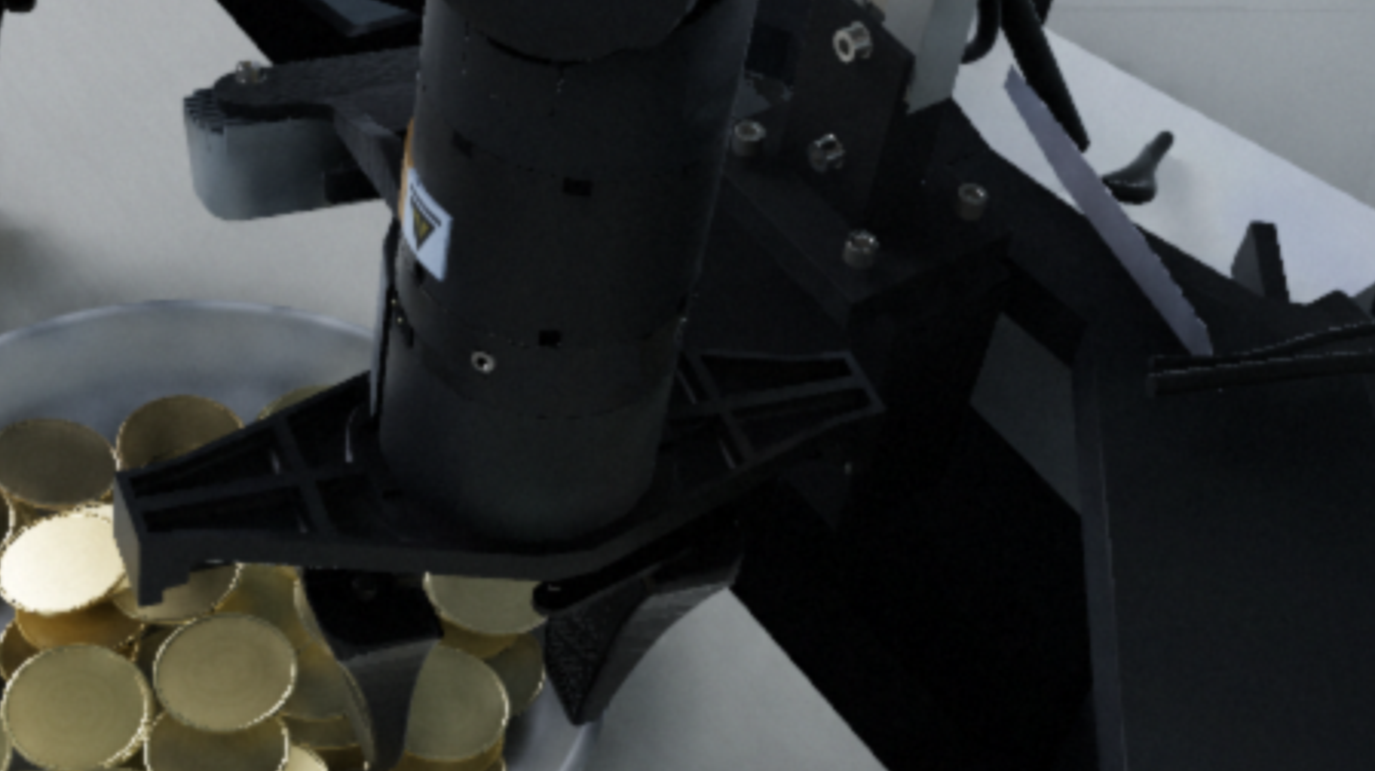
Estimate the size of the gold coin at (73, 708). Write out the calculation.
Actual size: about 3.3 cm
Endpoints: (3, 726), (146, 690)
Apparent size = sqrt((146 - 3)^2 + (726 - 690)^2) = 147 px
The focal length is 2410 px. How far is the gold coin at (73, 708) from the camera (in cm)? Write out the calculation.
Depth = focal length * actual size / apparent size = 2410 * 3.3 / 147 = 54.1 cm
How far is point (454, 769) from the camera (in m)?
0.57
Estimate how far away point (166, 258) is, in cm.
66.7
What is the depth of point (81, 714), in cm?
55.9
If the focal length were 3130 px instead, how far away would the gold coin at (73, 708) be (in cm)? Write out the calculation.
Depth = focal length * actual size / apparent size = 3130 * 3.3 / 147 = 70.3 cm
